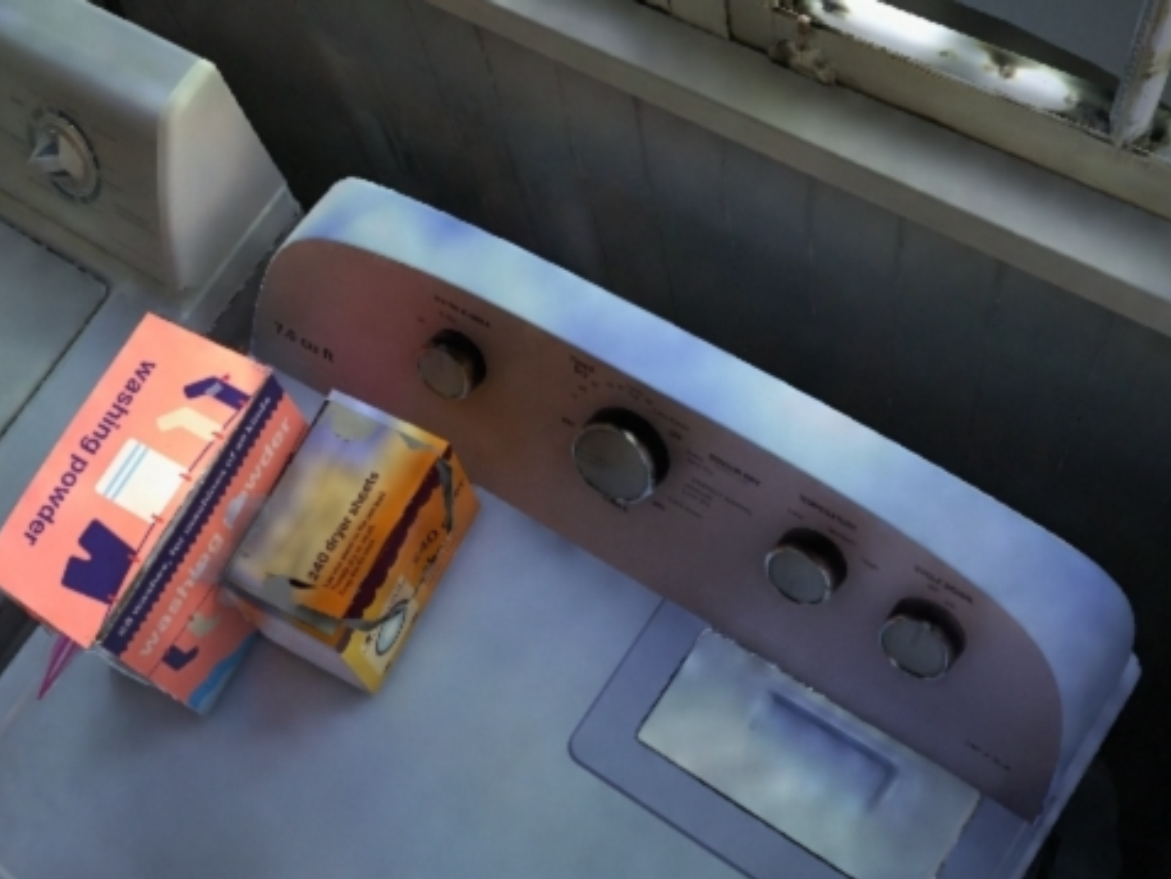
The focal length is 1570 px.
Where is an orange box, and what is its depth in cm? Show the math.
Position in the image: (65, 568)
Endpoints: (88, 647), (262, 363)
Span in pixels = √((262 - 88)² + (647 - 363)²) = 333 px
Physical span ≈ 23.0 cm
Distance from the camera = focal length × physical span / span in pixels = 1570 × 23.0 / 333 = 108.4 cm
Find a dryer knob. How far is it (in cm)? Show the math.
Position in the image: (907, 634)
Endpoints: (892, 609), (951, 667)
Span in pixels = √((951 - 892)² + (667 - 609)²) = 83 px
Physical span ≈ 5.1 cm
Distance from the camera = focal length × physical span / span in pixels = 1570 × 5.1 / 83 = 96.5 cm
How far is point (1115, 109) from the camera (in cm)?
98.0
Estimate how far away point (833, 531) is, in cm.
104.9
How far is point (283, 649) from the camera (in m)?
1.254
